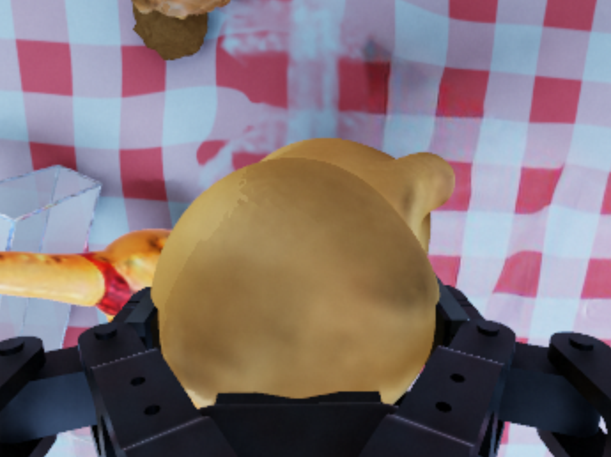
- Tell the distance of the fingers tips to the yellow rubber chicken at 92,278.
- 18.1 centimeters.
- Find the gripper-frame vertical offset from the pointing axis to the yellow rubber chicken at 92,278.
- 4.3 centimeters down.
